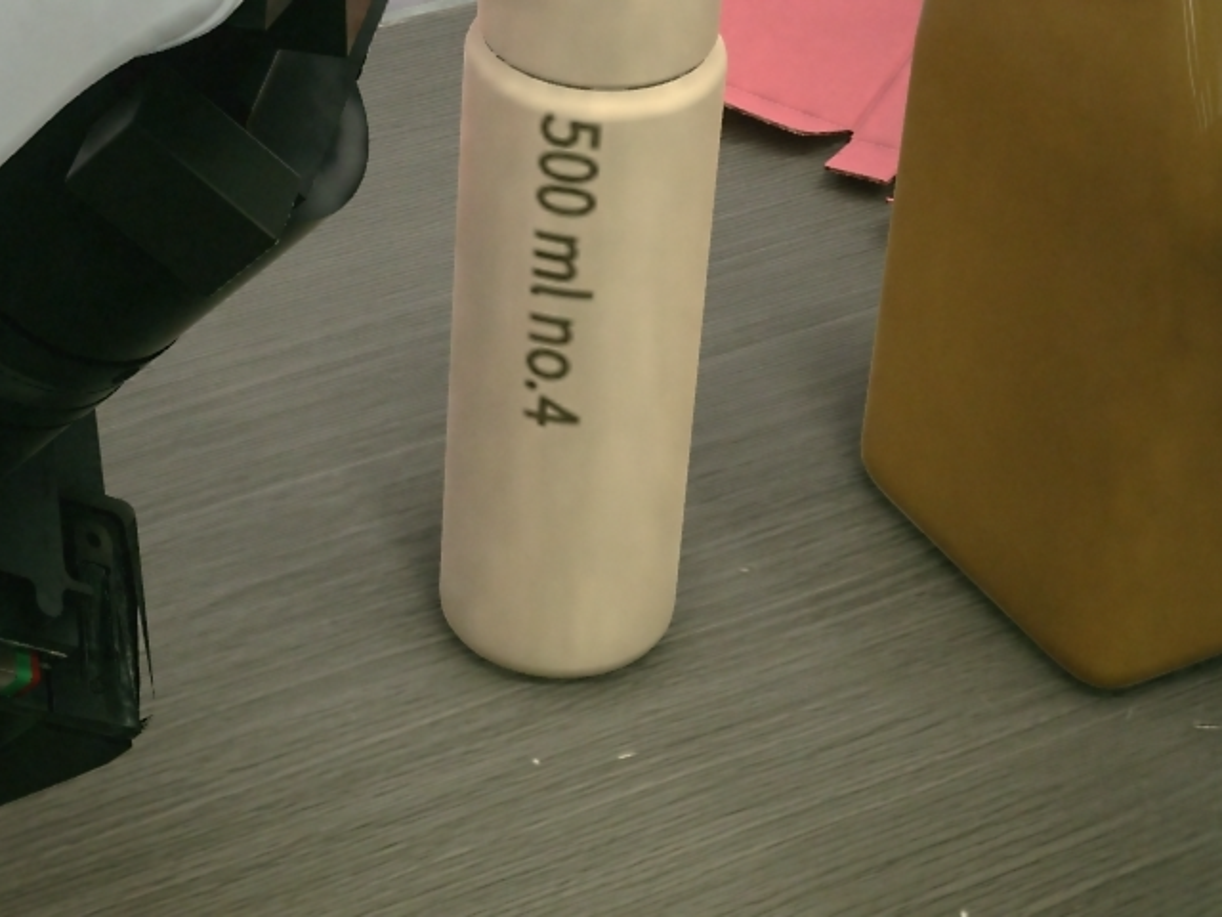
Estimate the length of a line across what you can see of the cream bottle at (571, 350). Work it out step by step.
Physical span ~ 5.8 cm
Edges: (450, 343), (698, 359)
Span in pixels = sqrt((698 - 450)**2 + (359 - 343)**2) = 249 px
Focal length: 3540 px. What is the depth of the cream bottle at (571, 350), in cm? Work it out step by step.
Depth = focal length * physical span / span in pixels = 3540 * 5.8 / 249 = 82.5 cm
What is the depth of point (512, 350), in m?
0.812
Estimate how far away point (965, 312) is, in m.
0.870
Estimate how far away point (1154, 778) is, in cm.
85.0
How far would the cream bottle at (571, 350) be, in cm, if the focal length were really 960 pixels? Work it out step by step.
Depth = focal length * physical span / span in pixels = 960 * 5.8 / 249 = 22.4 cm
